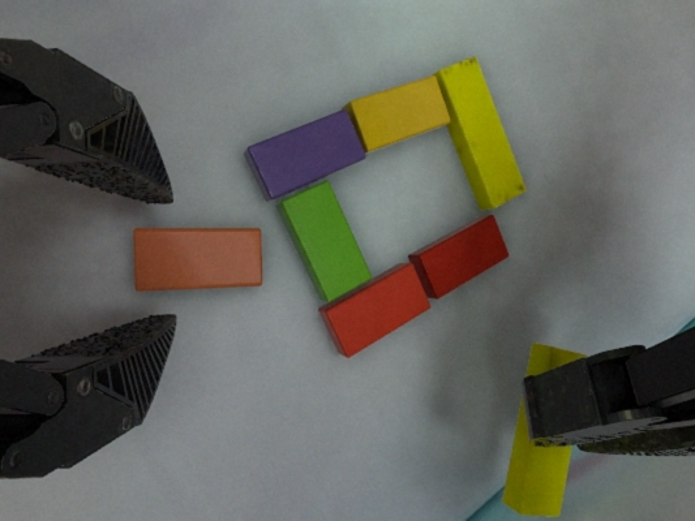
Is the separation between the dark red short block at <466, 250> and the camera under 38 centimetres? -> Yep
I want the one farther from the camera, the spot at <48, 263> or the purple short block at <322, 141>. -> The purple short block at <322, 141>
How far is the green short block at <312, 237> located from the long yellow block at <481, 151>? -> 12.4 centimetres
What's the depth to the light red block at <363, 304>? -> 26.0 centimetres
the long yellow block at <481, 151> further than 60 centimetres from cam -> Nope
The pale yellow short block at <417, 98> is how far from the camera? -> 27.4 centimetres
